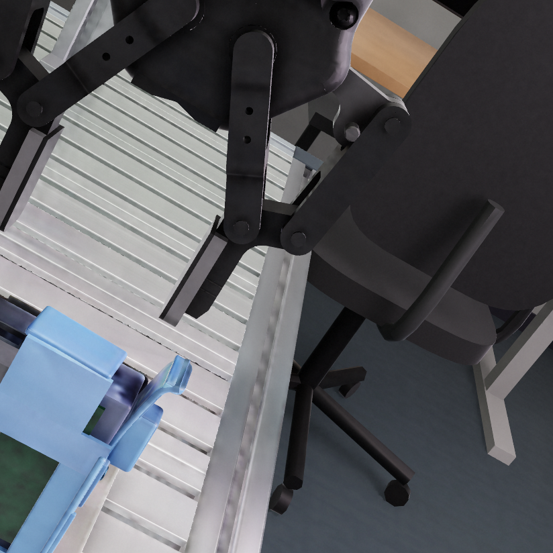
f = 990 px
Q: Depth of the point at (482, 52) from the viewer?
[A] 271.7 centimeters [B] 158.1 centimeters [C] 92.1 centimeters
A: [B] 158.1 centimeters
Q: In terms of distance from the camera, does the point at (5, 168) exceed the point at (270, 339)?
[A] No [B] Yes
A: [A] No
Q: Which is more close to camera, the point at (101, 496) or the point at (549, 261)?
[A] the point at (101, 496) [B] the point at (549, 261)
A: [A] the point at (101, 496)
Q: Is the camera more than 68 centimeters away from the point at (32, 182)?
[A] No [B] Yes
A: [A] No
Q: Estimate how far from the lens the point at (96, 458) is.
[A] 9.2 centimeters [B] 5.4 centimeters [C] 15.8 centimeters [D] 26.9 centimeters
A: [D] 26.9 centimeters
